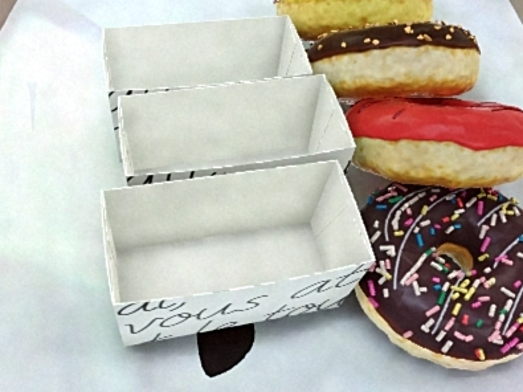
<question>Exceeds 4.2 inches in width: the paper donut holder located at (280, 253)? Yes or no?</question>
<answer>no</answer>
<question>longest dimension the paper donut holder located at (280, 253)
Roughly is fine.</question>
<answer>about 5 inches</answer>
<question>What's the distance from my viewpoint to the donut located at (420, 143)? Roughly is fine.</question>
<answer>about 10 inches</answer>
